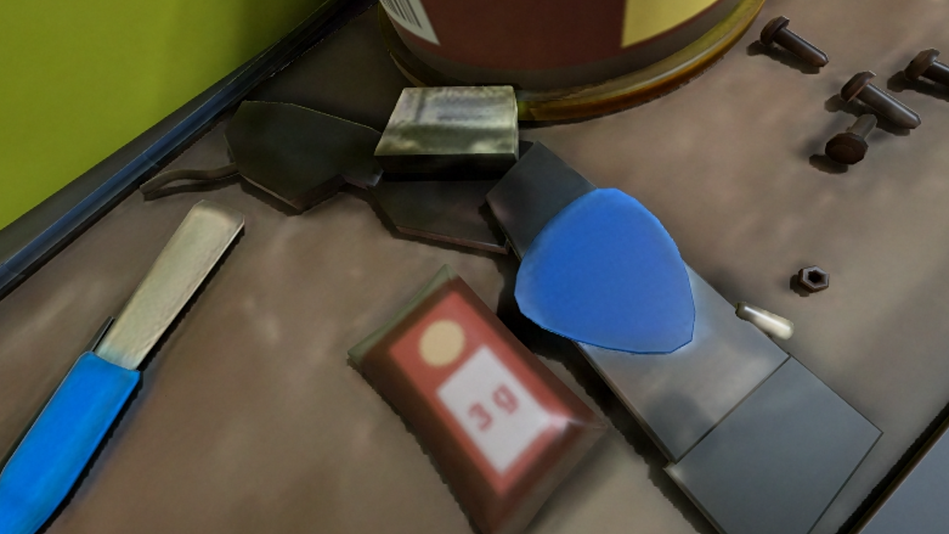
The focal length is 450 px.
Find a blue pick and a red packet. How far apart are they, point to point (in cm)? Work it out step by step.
Blue pick: pixel (577, 290), depth ≈ 7.5 cm
Red packet: pixel (484, 376), depth ≈ 7.1 cm
Difference in the image plane ≈ 2.0 cm
Depth difference = 7.5 − 7.1 = 0.4 cm
Distance = √(difference in the image plane² + depth difference²) = √(2.0² + 0.4²) = 2.0 cm
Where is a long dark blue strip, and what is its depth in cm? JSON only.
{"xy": [69, 221], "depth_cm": 11.3}
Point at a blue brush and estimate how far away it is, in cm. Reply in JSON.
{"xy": [41, 466], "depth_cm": 8.1}
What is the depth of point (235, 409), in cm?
8.6
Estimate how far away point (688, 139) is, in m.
0.093
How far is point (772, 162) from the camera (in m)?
0.087
